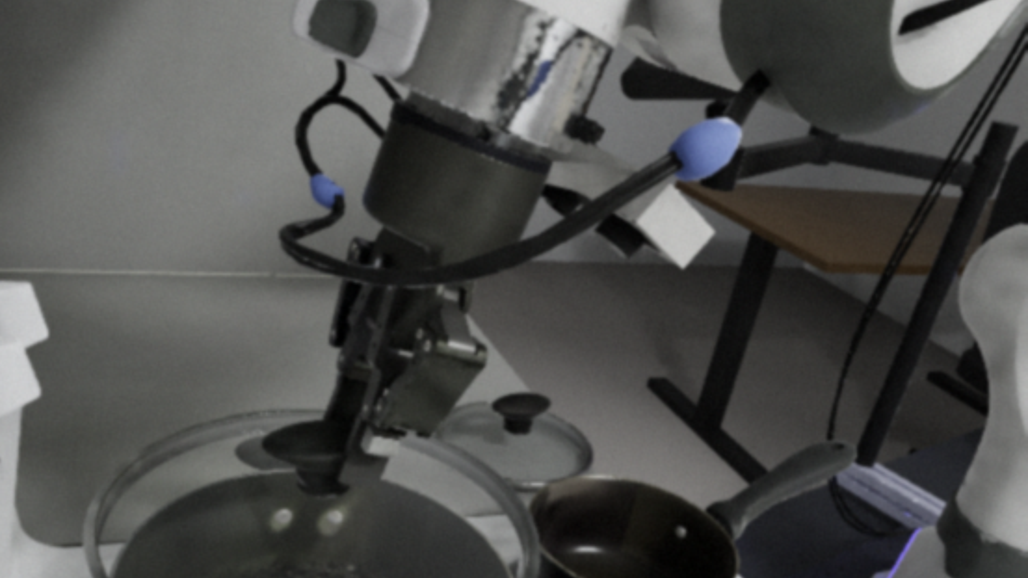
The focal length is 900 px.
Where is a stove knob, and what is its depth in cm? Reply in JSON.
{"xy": [10, 381], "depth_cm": 44.5}
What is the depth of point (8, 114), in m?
1.016
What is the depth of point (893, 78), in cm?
31.4
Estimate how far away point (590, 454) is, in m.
0.868
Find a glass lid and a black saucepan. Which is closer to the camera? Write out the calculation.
Glass lid: at (294, 573), depth ≈ 40.5 cm
Black saucepan: at (677, 571), depth ≈ 70.5 cm
Comparison: 40.5 < 70.5
Answer: glass lid
